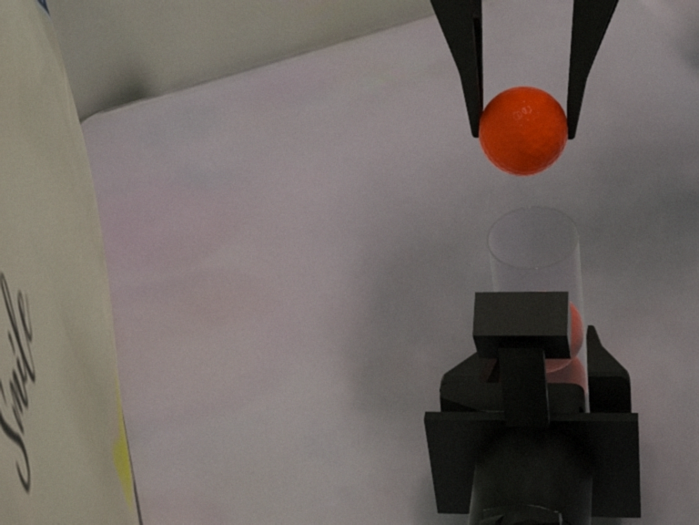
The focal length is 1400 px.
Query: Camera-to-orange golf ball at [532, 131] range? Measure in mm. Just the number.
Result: 657
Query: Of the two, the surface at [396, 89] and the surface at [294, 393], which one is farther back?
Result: surface at [396, 89]
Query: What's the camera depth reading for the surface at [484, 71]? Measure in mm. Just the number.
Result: 1034
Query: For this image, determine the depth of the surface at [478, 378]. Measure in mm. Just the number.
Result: 697
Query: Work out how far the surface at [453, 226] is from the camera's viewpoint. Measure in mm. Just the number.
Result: 917
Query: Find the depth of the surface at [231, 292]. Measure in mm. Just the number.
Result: 907
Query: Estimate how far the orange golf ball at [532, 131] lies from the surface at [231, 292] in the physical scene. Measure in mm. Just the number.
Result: 309
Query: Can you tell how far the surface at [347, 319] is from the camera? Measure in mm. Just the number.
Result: 871
